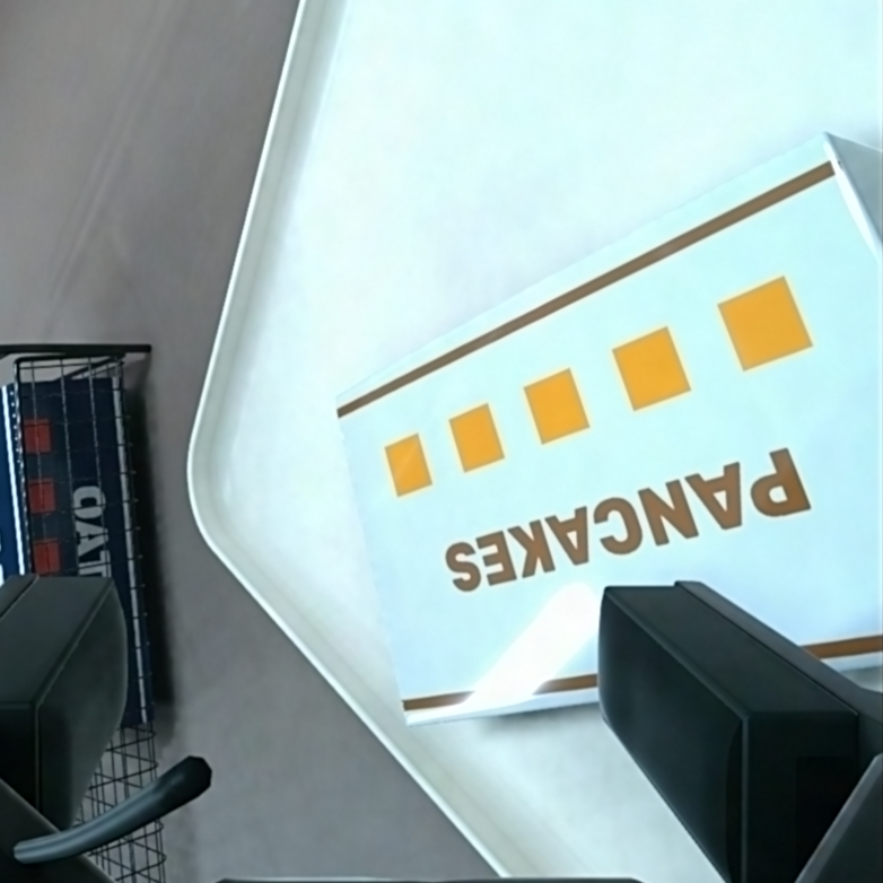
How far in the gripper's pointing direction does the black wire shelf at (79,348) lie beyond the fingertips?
28.7 cm
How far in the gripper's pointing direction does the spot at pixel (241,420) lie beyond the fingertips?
24.2 cm
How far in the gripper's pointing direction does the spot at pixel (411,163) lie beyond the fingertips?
16.9 cm
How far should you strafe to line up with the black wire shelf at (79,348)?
10.9 cm left
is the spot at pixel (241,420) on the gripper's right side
no
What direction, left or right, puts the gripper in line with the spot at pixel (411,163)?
right
